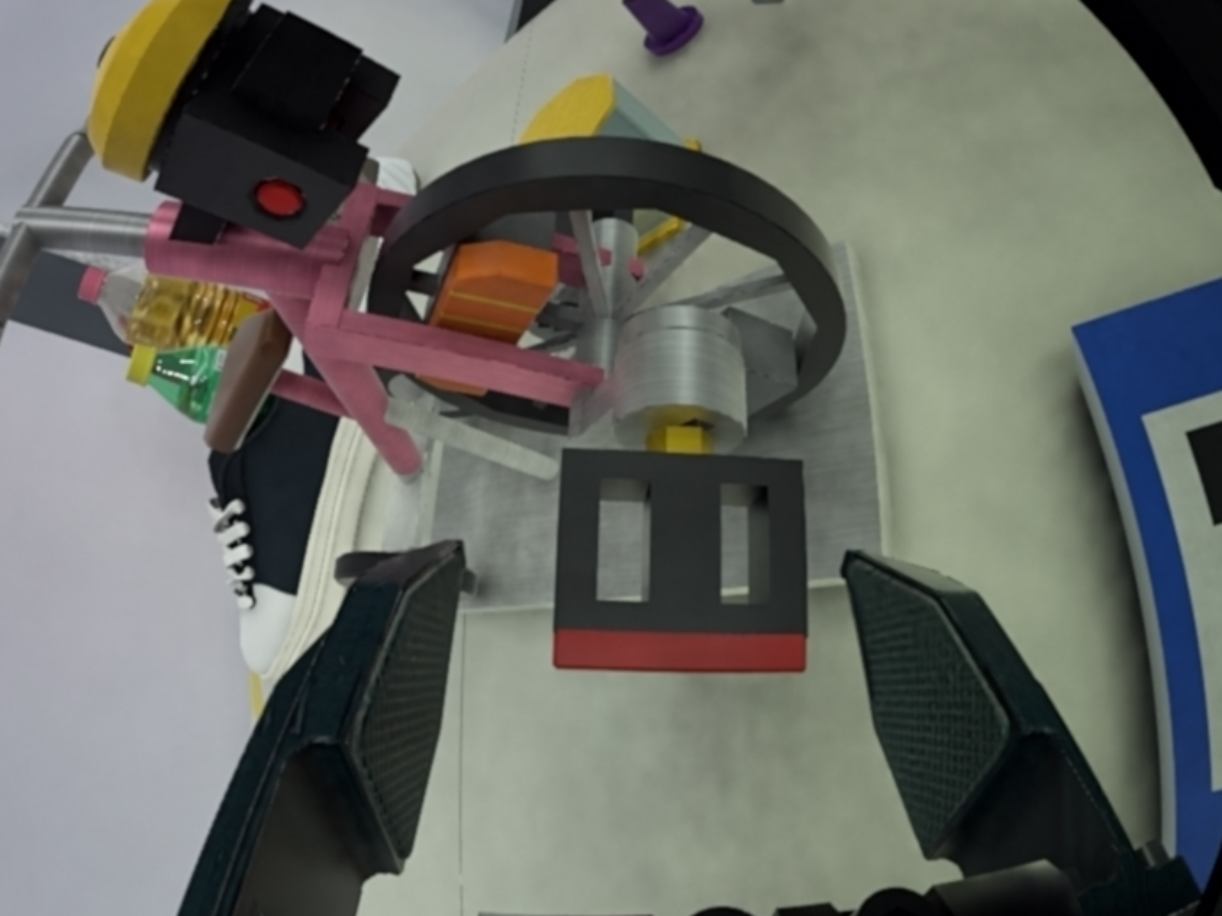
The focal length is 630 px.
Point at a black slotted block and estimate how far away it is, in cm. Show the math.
Pixel: (625, 631)
Edges: (556, 542), (807, 548)
Apparent span = √((807 − 556)² + (548 − 542)²) = 251 px
Actual span ≈ 4.6 cm
Distance from the camera = focal length × actual span ÷ apparent span = 630 × 4.6 ÷ 251 = 11.5 cm
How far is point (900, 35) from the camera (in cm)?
20.6
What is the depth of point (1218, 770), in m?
0.084
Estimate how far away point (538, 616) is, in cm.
29.2
